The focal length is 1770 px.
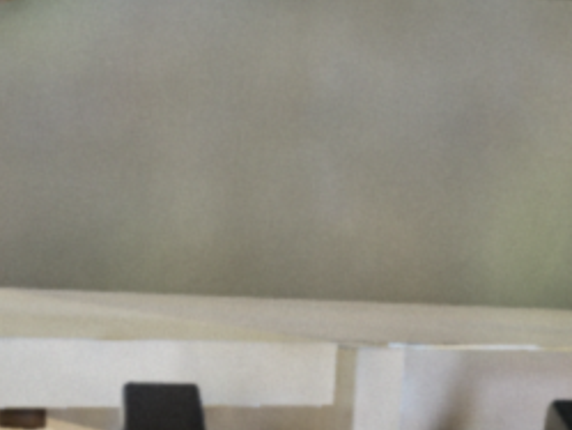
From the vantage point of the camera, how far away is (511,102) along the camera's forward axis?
110.0cm

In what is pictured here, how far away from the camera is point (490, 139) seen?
109.0 centimetres

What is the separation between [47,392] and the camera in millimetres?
480

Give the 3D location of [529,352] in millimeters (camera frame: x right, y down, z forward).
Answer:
(80, 46, 588)

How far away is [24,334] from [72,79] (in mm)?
442

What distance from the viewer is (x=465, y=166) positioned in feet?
3.539

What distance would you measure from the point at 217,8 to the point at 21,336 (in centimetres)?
51.3

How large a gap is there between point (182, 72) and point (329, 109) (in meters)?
0.102

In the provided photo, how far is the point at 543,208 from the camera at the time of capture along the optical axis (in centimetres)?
111.9

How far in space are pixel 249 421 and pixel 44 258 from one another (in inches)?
13.47

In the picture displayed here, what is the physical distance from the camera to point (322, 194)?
1.014 m

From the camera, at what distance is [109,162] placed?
92.8cm

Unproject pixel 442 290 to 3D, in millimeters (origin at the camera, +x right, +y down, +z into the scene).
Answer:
(94, 46, 1070)

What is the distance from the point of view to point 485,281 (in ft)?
3.580

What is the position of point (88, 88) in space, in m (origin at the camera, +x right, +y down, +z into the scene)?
(-0.103, -0.066, 0.919)

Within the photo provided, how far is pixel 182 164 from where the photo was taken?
956 mm
